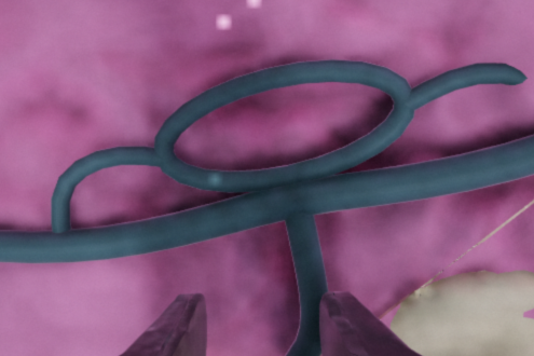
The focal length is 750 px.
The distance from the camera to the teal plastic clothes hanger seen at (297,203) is 149 millimetres.
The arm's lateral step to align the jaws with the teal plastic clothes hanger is 8 millimetres right.
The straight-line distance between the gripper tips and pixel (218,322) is 31 millimetres.
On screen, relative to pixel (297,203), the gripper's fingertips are lower.
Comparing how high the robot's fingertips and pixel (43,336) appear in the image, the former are higher.
